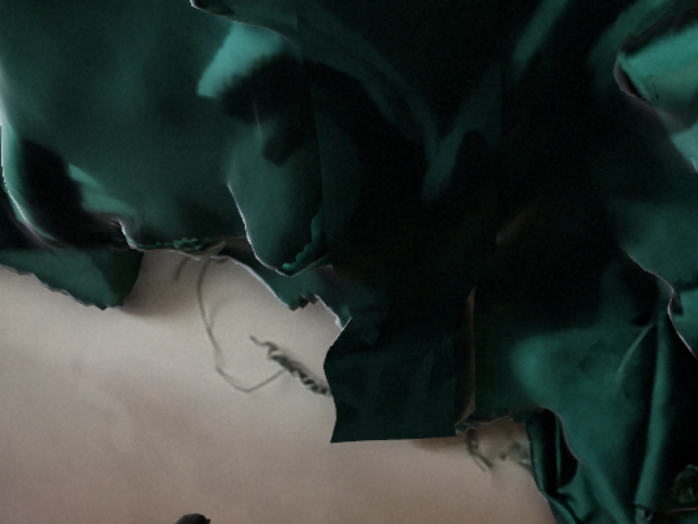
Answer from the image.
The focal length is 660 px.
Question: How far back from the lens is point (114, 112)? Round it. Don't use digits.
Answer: Thirteen centimetres.

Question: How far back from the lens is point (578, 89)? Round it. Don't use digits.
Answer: Twelve centimetres.

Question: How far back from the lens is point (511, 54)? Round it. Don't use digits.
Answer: Eleven centimetres.

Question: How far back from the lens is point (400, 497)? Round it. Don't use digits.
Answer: Twenty centimetres.

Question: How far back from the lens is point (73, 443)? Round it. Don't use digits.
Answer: Twenty-one centimetres.

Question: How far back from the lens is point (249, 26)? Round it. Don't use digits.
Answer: Eleven centimetres.

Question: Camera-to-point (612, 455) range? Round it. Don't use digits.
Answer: Seventeen centimetres.

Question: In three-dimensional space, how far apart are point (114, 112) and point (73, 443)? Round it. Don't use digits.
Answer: Twelve centimetres.

